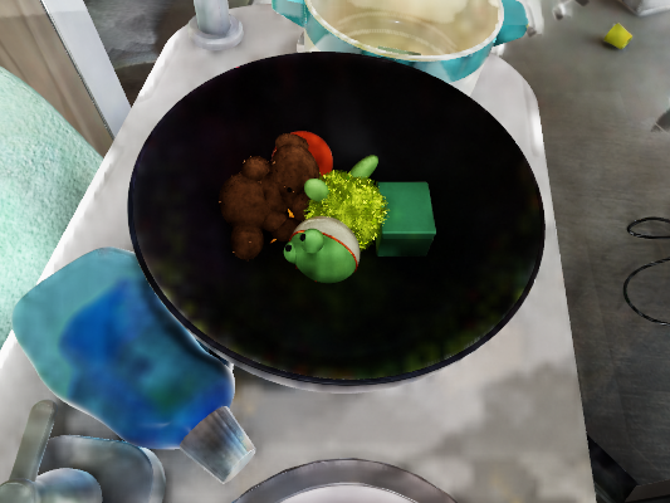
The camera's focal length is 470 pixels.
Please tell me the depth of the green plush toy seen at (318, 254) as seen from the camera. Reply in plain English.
The green plush toy seen at (318, 254) lies at roughly 8.0 inches from the camera.
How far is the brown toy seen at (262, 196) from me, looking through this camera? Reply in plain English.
In this image, the depth of the brown toy seen at (262, 196) is roughly 9.0 inches.
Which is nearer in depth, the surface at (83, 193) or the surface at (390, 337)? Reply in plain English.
Of the surface at (390, 337) and the surface at (83, 193), the one nearer the lens is the surface at (390, 337).
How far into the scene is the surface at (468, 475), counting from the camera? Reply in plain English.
The surface at (468, 475) has a depth from the camera of 8.8 inches.
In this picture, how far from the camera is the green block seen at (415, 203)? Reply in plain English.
Measured from the camera, the green block seen at (415, 203) is 9.2 inches away.
